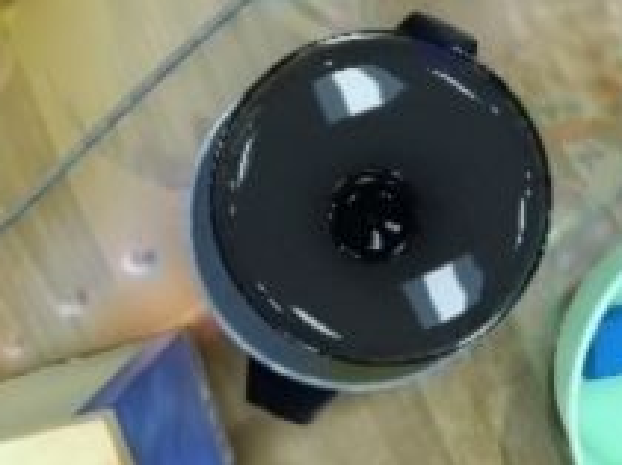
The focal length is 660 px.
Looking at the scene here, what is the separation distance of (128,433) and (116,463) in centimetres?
1.6

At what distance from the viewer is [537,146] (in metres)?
0.214

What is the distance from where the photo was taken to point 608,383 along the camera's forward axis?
290mm

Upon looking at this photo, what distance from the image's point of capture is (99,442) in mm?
180

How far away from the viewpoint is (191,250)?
234 millimetres

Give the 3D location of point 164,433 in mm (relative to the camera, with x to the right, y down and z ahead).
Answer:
(-54, 71, 226)

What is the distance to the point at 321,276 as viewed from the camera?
22.1cm

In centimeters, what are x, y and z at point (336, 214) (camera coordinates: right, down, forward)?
(0.8, -0.5, 20.0)

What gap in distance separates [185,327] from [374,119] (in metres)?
0.137

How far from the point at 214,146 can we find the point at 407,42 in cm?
7.8

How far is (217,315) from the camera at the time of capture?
0.236 meters

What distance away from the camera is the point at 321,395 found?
241 millimetres

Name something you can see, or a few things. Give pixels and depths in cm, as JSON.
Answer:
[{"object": "black pot lid", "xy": [380, 202], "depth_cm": 19.9}]

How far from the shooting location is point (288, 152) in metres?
0.215

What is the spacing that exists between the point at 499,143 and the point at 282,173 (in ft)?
0.232
